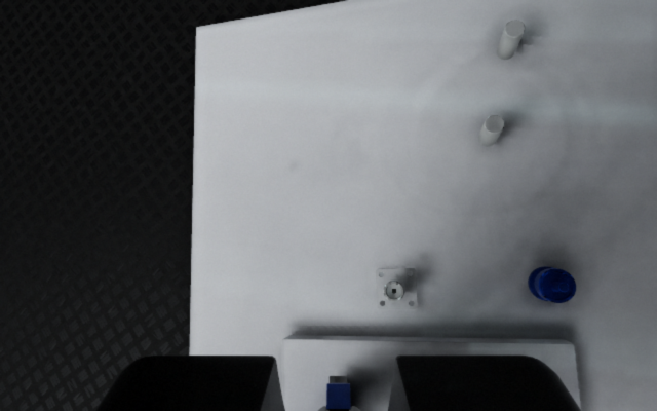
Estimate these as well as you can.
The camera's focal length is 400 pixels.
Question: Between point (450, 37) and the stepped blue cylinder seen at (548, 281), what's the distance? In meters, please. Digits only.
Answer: 0.114

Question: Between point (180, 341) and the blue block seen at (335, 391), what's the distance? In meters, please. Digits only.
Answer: 0.093

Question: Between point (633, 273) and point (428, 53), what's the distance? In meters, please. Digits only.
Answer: 0.125

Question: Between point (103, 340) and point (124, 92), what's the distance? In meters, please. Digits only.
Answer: 0.139

